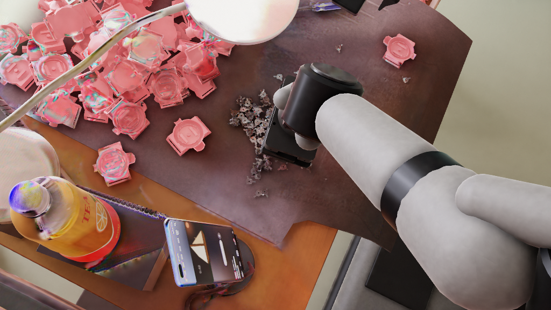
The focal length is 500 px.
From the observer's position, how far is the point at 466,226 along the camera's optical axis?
0.284 metres

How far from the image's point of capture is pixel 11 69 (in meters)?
0.751

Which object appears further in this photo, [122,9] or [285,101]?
[122,9]

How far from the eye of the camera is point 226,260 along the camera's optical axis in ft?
2.051

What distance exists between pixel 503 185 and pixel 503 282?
0.171ft

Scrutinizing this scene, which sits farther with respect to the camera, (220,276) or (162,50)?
(162,50)

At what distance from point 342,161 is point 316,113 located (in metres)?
0.068

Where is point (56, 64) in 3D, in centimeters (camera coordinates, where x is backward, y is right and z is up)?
(-74.2, -32.2, 13.2)

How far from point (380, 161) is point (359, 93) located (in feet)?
0.375

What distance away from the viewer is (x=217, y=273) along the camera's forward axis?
59.3cm

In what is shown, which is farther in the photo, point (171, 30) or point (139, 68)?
point (171, 30)

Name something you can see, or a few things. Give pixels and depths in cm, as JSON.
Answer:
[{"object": "tea bottle", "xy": [84, 234], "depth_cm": 52.8}, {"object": "smartphone", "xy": [200, 247], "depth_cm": 57.6}]

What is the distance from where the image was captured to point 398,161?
0.348 metres

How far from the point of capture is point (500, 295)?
0.908ft

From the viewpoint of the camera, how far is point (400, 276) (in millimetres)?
1172

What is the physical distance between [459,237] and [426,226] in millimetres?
24

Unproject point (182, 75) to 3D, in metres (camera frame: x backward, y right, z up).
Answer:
(-0.761, -0.141, 0.120)

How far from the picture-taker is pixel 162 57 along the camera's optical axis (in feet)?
2.358
